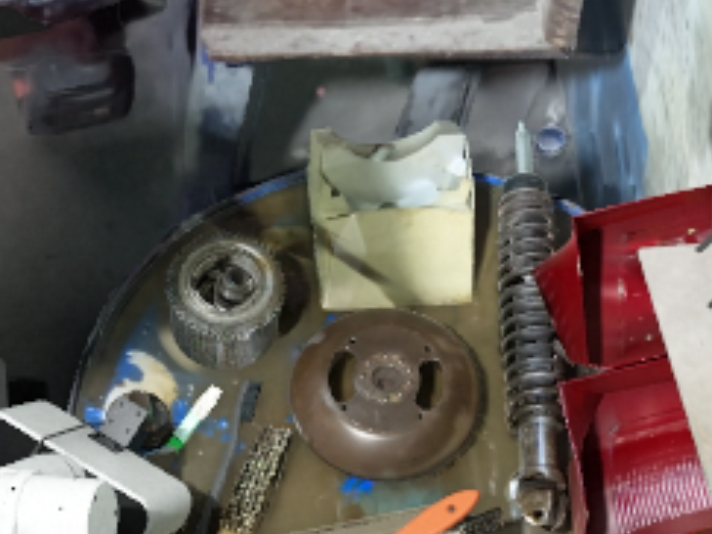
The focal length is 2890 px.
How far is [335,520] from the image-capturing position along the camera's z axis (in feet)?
7.905

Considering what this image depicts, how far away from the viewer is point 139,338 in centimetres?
248.8

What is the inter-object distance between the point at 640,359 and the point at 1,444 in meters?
0.531

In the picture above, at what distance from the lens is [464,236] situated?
2514mm

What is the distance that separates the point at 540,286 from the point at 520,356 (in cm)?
6.5

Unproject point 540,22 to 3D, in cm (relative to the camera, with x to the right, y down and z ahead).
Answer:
(16.9, -22.5, 266.3)

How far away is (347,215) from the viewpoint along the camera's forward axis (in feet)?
8.198

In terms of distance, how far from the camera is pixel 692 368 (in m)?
2.193

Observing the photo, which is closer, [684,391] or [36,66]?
[684,391]

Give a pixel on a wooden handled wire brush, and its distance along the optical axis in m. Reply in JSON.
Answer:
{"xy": [238, 517], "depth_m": 2.376}

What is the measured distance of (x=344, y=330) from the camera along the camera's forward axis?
2460 millimetres

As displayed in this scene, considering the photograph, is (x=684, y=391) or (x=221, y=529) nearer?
(x=684, y=391)

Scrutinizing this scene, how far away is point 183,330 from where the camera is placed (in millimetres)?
2446

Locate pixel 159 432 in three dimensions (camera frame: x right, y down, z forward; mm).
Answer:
(-166, 140, 2439)

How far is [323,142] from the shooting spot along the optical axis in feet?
8.311

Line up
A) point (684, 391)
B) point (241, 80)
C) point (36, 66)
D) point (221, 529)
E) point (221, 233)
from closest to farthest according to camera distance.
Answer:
1. point (684, 391)
2. point (221, 529)
3. point (221, 233)
4. point (241, 80)
5. point (36, 66)

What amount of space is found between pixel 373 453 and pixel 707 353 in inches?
13.31

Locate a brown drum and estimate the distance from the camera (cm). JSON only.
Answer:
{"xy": [344, 441], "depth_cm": 241.3}

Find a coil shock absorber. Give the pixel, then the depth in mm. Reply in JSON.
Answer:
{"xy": [537, 482], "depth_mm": 2390}

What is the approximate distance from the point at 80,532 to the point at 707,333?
512 mm
